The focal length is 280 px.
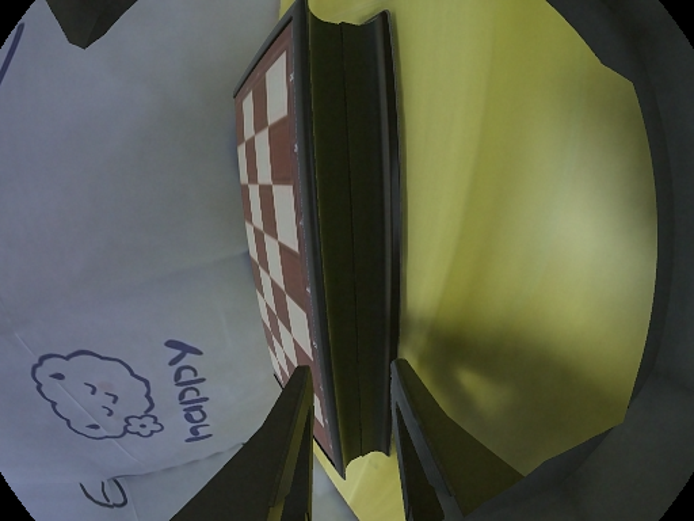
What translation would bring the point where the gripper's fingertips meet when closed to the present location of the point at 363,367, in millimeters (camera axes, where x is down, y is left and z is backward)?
(9, -6, -27)

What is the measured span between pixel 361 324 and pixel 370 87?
0.314 feet

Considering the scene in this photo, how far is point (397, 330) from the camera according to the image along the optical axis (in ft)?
0.394

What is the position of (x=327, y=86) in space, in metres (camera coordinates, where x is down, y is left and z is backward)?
(-0.060, 0.007, -0.084)

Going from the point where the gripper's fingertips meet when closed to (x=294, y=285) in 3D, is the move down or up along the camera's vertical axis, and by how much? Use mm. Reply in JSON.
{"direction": "up", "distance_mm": 31}

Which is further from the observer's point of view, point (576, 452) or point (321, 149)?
point (321, 149)

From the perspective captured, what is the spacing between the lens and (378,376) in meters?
0.132

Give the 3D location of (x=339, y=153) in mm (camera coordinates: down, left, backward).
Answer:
(-37, 3, -94)

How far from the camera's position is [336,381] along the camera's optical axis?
0.388ft

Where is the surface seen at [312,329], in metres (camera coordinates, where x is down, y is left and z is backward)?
(0.028, 0.014, -0.113)

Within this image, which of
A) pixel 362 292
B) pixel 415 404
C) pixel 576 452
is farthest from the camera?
pixel 362 292

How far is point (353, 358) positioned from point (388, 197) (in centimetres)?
7.3

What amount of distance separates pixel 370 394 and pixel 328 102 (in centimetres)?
13.5

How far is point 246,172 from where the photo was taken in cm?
16.2

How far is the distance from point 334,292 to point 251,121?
102mm

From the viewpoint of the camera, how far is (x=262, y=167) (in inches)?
5.05

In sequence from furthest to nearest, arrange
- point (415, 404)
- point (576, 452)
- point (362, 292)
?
point (362, 292), point (415, 404), point (576, 452)

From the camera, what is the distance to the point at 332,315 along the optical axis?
0.356 ft

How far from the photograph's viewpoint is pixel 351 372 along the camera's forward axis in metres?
0.125

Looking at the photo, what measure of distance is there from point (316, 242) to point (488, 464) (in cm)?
7.9

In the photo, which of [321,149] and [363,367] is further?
[363,367]

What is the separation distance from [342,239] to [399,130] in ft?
0.149

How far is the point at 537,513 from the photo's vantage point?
9 mm

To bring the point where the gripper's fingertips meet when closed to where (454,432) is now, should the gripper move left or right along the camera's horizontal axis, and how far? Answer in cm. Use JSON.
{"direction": "right", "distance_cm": 2.5}

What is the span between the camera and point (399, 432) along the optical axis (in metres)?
0.082

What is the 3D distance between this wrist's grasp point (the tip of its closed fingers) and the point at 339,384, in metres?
0.028

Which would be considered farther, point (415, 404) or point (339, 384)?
point (339, 384)
